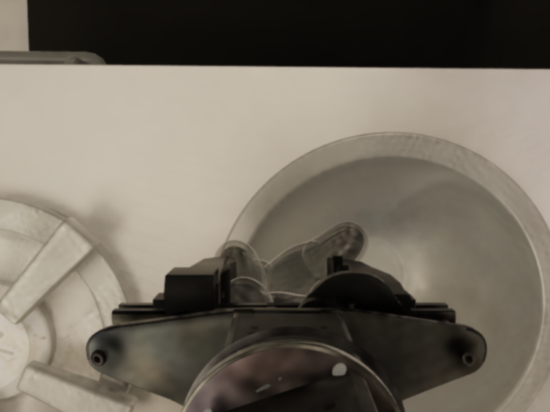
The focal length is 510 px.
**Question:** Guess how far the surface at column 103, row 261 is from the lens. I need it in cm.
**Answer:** The distance from the camera to the surface at column 103, row 261 is 22.2 cm.

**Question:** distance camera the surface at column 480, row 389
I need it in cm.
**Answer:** In camera coordinates, the surface at column 480, row 389 has a depth of 25.2 cm.

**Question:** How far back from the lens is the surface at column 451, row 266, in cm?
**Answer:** From where the picture was taken, the surface at column 451, row 266 is about 27.9 cm away.

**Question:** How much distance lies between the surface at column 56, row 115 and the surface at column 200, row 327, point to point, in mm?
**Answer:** From the surface at column 56, row 115 to the surface at column 200, row 327 it is 144 mm.

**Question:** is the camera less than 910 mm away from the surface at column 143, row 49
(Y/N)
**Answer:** Y.

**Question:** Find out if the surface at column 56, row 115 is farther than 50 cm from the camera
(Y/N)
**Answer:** N.

